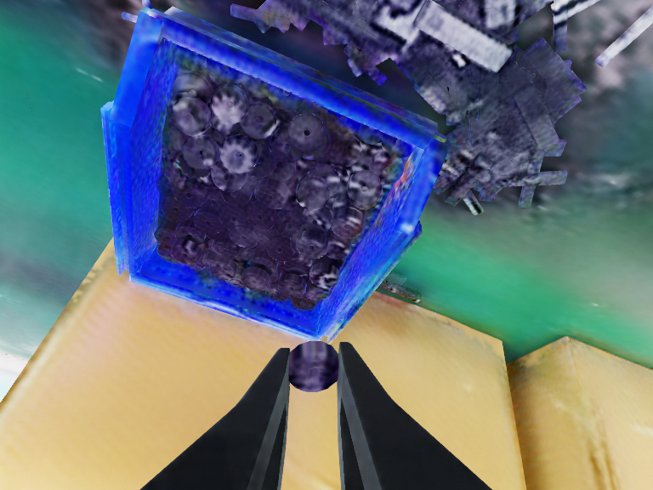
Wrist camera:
Question: Between the grey strip at pixel (474,48) and the dark round bumper at pixel (321,371), what's closest to the camera? Answer in JSON.
Answer: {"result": "dark round bumper"}

Question: Between the spot at (439,387) and the spot at (140,310), what's closest to the camera? Answer in JSON.
Answer: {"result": "spot at (140,310)"}

Question: Between the spot at (460,178) and the spot at (102,206), what's closest to the camera? Answer in JSON.
Answer: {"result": "spot at (460,178)"}

Question: Between the spot at (567,394) and the spot at (224,443), what's closest to the camera? Answer in JSON.
Answer: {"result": "spot at (224,443)"}

